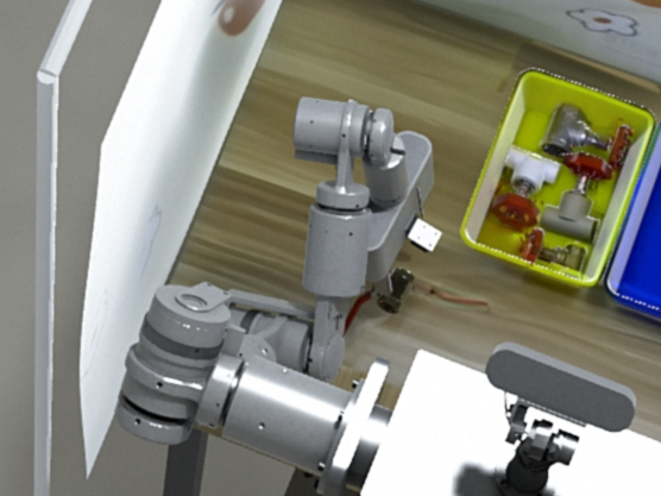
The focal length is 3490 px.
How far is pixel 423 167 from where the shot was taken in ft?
13.357

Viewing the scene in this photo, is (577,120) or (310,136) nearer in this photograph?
(310,136)

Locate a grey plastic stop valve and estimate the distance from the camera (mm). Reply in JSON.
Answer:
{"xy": [575, 218], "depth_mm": 4278}

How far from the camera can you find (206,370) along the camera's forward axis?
3.690 meters

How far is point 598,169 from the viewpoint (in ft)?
14.114

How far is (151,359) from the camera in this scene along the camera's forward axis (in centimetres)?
367.5

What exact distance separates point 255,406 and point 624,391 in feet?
1.376

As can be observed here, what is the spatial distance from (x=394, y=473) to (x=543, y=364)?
0.743 feet

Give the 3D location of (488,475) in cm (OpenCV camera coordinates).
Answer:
(16.2, 23.4, 359.8)

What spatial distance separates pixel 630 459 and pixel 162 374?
499mm

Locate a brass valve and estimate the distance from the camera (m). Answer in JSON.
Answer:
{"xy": [575, 249], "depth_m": 4.274}

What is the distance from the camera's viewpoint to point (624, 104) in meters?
4.301

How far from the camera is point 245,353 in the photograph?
12.737ft

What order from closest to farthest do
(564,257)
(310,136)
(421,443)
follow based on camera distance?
(421,443) → (310,136) → (564,257)

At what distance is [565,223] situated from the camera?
4279 mm

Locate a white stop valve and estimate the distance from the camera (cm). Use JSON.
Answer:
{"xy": [510, 203], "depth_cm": 426.2}

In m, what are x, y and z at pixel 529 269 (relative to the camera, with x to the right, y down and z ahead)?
(0.243, 0.026, 4.260)

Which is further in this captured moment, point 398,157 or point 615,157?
point 615,157

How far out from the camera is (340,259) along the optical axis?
3.945 m

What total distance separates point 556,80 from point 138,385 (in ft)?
2.827
